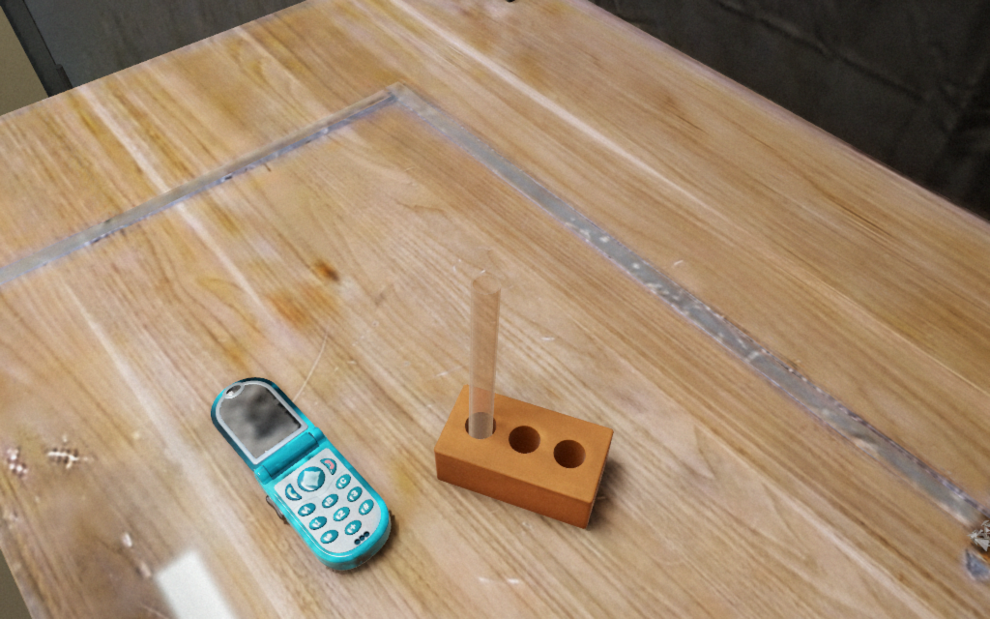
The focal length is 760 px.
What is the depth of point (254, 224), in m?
0.641
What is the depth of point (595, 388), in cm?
53.7
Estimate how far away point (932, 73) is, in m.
0.621
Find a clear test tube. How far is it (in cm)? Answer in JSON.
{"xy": [482, 420], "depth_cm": 46.1}
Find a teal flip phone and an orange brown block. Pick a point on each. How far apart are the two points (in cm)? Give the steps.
Teal flip phone: at (328, 478), depth ≈ 47.1 cm
Orange brown block: at (561, 478), depth ≈ 45.0 cm
Gap in the image plane ≈ 14.3 cm
Depth gap = 47.1 - 45.0 = 2.1 cm
Straight-line distance = sqrt(gap in the image plane^2 + depth gap^2) = sqrt(14.3^2 + 2.1^2) = 14.5 cm
